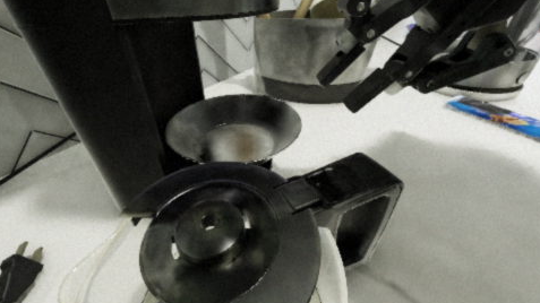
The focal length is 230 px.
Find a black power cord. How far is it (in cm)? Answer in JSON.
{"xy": [10, 286], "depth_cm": 16.6}
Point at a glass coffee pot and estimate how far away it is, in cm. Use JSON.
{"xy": [145, 297], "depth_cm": 16.3}
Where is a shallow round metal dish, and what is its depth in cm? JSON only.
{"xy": [241, 140], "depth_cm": 24.5}
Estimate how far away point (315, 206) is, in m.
0.109
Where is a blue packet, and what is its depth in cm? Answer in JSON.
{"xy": [533, 130], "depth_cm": 29.9}
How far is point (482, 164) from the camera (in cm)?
26.8
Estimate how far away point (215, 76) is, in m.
0.515
